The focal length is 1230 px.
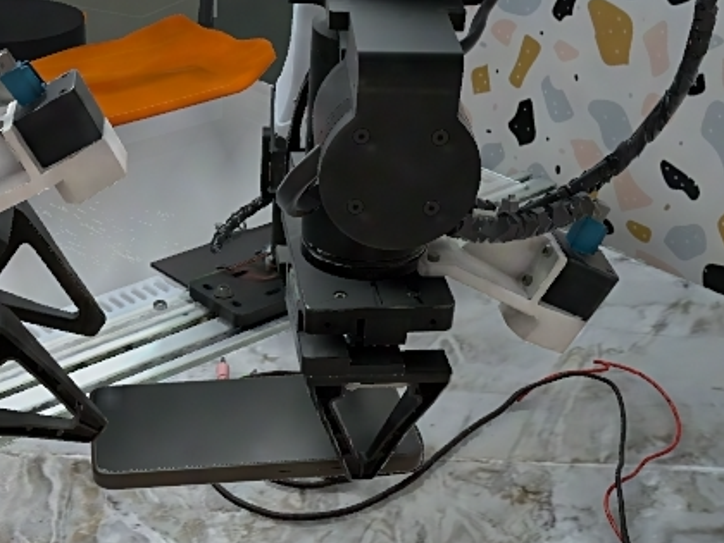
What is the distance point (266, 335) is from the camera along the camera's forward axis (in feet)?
3.034

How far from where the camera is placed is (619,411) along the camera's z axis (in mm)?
857

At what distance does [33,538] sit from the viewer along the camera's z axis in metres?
0.685

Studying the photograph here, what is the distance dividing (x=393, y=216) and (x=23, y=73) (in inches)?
6.75

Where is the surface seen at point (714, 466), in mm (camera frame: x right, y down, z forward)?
(220, 125, 806)

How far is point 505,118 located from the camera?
4.069 feet

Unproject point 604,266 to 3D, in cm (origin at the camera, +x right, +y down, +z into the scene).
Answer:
(10.8, -0.1, 58.1)

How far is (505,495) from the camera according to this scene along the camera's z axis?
29.94 inches

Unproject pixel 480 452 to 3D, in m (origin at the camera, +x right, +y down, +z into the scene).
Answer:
(0.075, 0.117, 0.800)

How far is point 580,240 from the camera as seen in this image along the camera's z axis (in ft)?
1.887

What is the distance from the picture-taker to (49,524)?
697 millimetres

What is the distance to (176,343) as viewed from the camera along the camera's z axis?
0.898 meters

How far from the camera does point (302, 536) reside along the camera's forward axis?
70.8 cm
